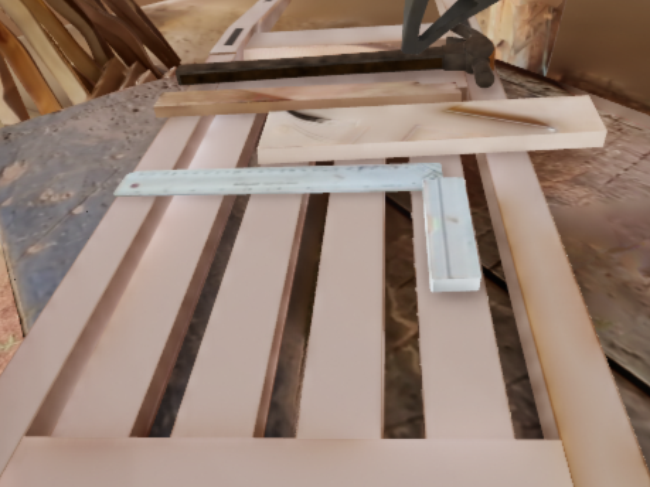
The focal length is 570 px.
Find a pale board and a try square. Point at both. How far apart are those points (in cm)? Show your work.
Pale board: pixel (279, 128), depth: about 52.6 cm
Try square: pixel (452, 203), depth: about 41.9 cm
Difference in the image plane: about 15.4 cm
Depth difference = 52.6 - 41.9 = 10.7 cm
Total distance = sqrt(difference in the image plane^2 + depth difference^2) = sqrt(15.4^2 + 10.7^2) = 18.8 cm
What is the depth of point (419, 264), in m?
0.387
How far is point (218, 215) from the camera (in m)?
0.454
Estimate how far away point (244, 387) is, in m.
0.317
